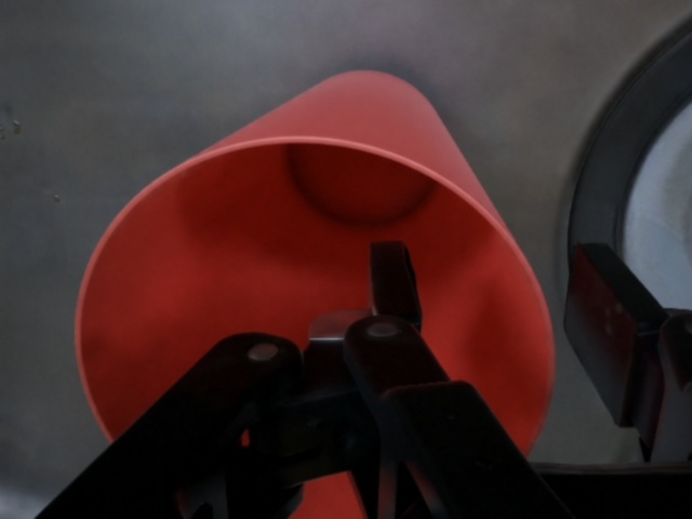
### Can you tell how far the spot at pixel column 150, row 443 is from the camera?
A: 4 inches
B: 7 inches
A: 4 inches

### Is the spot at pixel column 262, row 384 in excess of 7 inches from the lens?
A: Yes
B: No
B: No

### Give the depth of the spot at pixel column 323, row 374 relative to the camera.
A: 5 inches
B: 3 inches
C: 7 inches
A: 5 inches

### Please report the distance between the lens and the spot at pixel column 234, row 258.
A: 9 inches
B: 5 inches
A: 9 inches

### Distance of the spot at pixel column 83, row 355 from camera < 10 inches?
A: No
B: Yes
B: Yes

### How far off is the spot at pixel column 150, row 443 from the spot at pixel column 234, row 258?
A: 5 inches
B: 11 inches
A: 5 inches

